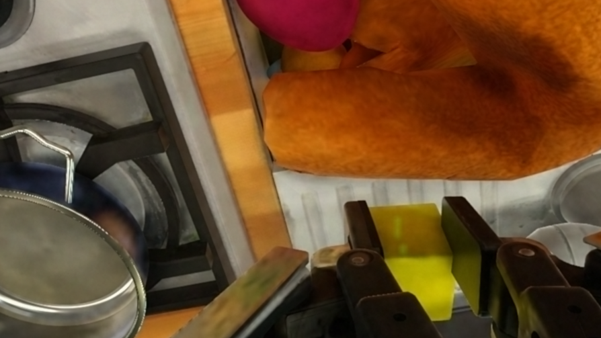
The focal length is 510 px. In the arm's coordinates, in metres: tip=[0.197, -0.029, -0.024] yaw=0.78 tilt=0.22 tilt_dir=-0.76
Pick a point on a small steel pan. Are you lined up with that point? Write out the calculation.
Small steel pan: pixel (18, 236)
Going straight down, the gripper lands at: (372, 126)
Offset right in the image ≈ -0.160 m
Offset up in the image ≈ -0.031 m
Image right, in the arm's axes = (cos(yaw), sin(yaw)) = (cos(0.78), sin(0.78)) = (0.711, 0.703)
Image up, in the arm's axes = (-sin(yaw), cos(yaw)) = (-0.703, 0.711)
Move = offset right × image right + offset up × image up = -0.160 × (0.711, 0.703) + (-0.031) × (-0.703, 0.711) = (-0.092, -0.135) m
Goal = tip + move = (0.197, -0.029) + (-0.092, -0.135) = (0.105, -0.164) m
Length of the move = √((-0.092)² + (-0.135)²) = 0.163 m
Lined up (within 0.02 m)? 0.163 ≥ 0.02, so no
